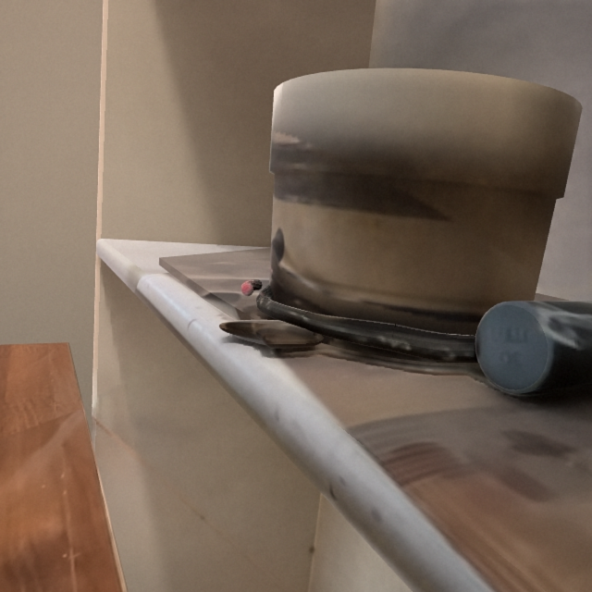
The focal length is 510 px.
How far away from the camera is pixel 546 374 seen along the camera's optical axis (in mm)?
184

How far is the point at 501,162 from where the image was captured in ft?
0.687

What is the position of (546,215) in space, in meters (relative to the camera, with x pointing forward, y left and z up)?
(0.238, -0.116, 0.037)

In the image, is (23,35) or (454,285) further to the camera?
(23,35)

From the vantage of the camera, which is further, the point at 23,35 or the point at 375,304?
the point at 23,35

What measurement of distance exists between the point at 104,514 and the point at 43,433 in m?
0.190

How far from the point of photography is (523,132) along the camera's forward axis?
209 mm

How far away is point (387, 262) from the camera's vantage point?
221mm

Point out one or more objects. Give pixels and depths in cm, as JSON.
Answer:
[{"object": "blue-grey cylinder", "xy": [544, 334], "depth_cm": 18.3}, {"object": "dark brown scrap", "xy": [260, 329], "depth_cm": 22.0}]

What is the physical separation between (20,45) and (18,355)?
87.5cm

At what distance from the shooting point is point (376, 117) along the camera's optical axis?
0.689ft

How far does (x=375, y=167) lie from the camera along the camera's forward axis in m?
0.213

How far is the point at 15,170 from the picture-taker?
4.387 ft

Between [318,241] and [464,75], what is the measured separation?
0.090 m

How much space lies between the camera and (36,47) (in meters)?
1.305

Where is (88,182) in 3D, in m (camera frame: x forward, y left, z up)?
(1.422, 0.576, 0.314)

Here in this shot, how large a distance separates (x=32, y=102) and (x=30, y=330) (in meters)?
0.610
